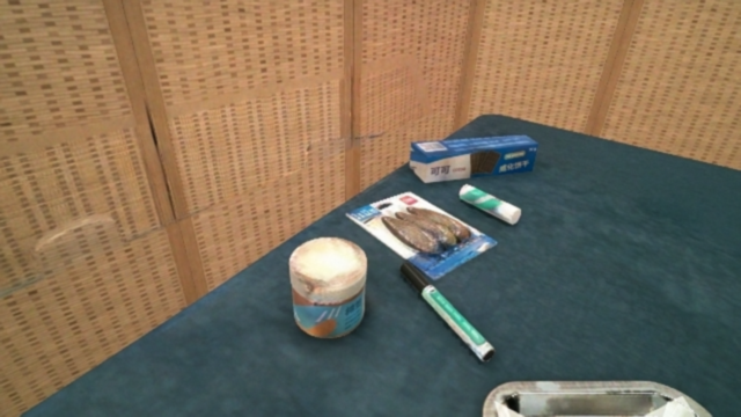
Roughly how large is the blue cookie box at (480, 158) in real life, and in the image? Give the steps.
Real size ~ 22.2 cm
Opposite edges: (409, 162), (535, 155)
Size in the image = sqrt((535 - 409)**2 + (162 - 155)**2) = 126 px
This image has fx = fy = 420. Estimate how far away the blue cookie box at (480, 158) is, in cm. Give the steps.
Depth = focal length * real size / size in the image = 420 * 22.2 / 126 = 74.0 cm
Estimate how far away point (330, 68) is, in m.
1.04
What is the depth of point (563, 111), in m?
1.51
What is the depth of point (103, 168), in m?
0.80
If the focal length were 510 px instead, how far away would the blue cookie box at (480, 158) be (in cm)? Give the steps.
Depth = focal length * real size / size in the image = 510 * 22.2 / 126 = 89.9 cm
